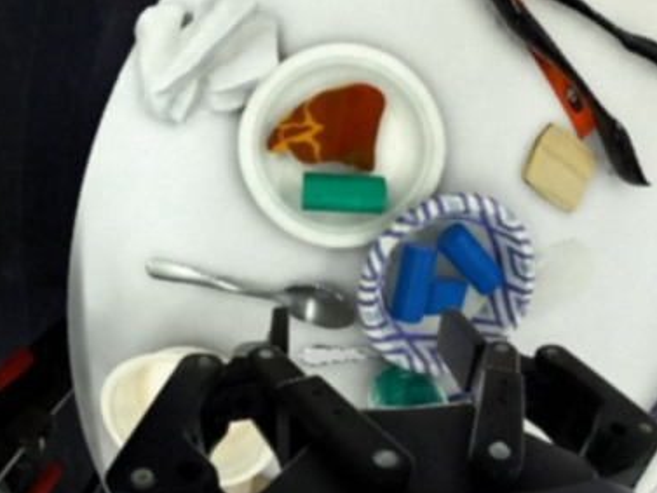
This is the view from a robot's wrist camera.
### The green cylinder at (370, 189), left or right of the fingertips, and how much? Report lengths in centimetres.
right: 2.3 cm

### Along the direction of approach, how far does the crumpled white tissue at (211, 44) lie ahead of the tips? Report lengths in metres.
0.104 m

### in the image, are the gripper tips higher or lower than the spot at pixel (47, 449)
higher

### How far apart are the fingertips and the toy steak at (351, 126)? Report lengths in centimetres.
15.7 cm

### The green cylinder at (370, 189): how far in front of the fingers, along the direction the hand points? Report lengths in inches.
4.5 in

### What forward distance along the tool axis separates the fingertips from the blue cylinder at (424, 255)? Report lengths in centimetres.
11.2 cm

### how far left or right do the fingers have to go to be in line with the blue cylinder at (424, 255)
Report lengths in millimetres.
right: 66 mm

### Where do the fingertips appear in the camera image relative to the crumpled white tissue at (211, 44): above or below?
below

